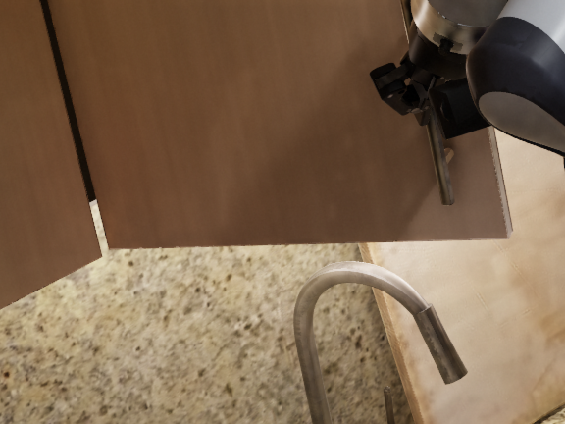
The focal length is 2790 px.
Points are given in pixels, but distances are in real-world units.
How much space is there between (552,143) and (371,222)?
42.9 cm

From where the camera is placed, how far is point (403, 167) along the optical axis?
252.1 centimetres

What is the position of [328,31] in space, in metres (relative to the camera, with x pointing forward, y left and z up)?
(2.486, -0.041, 0.160)

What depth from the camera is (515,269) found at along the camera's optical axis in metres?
3.387

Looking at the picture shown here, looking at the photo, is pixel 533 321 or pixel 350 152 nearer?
pixel 350 152

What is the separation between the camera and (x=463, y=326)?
3.342 meters

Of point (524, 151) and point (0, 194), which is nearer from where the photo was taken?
point (0, 194)

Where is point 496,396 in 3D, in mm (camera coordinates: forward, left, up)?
(3375, -259, -222)

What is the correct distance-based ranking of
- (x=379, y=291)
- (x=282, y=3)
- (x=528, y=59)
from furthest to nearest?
(x=379, y=291) > (x=282, y=3) > (x=528, y=59)

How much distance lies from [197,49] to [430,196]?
0.250 meters

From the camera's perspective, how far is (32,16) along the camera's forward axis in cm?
255.7

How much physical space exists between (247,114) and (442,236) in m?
0.210

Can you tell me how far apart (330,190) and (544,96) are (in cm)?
48.0

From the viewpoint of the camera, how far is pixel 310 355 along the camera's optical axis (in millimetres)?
3177

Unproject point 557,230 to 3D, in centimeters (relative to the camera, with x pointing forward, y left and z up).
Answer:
(342.5, -33.8, -2.2)

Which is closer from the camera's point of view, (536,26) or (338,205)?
(536,26)

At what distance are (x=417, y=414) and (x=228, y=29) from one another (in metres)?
0.915

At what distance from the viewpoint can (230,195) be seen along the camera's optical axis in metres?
2.598

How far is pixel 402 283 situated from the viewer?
10.033ft

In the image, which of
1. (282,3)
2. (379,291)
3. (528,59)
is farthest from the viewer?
(379,291)

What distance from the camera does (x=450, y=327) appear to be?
3330mm

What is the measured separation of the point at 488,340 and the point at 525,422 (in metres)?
0.118

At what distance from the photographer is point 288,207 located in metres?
2.582
